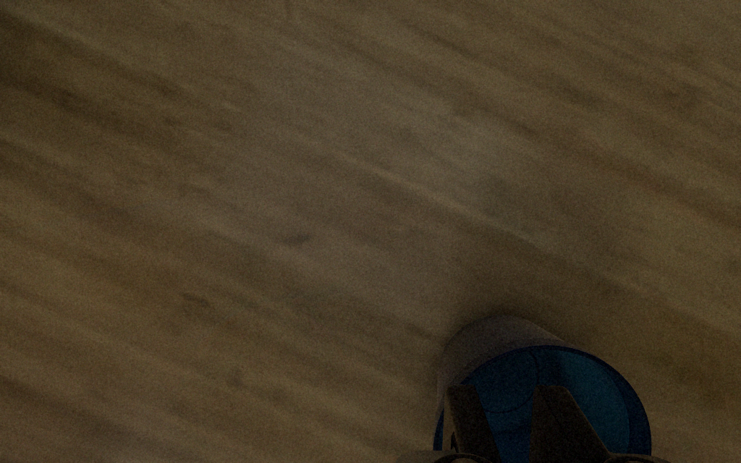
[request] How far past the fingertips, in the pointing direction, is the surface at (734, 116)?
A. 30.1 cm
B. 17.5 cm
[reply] B. 17.5 cm
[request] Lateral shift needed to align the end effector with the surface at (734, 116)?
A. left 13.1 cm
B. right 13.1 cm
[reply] B. right 13.1 cm
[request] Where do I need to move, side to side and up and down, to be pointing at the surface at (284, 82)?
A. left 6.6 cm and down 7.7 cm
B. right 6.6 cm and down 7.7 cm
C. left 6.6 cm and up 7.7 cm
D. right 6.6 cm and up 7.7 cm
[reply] C. left 6.6 cm and up 7.7 cm
